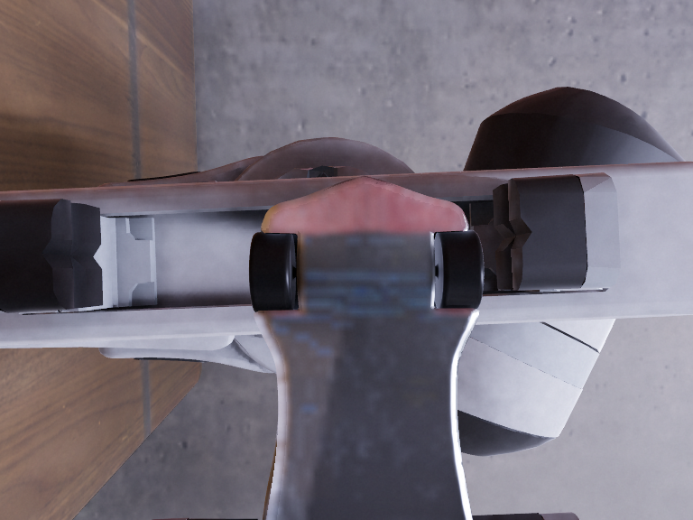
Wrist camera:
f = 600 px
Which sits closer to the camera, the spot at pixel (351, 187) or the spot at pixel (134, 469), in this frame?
The spot at pixel (351, 187).
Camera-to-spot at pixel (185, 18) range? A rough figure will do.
0.74 m.
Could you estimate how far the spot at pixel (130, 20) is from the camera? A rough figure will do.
0.56 m.
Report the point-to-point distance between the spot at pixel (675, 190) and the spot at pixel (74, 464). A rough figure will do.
0.44 m.
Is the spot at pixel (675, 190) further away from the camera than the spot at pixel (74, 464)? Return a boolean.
False
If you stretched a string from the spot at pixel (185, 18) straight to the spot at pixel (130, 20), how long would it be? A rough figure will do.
0.20 m.
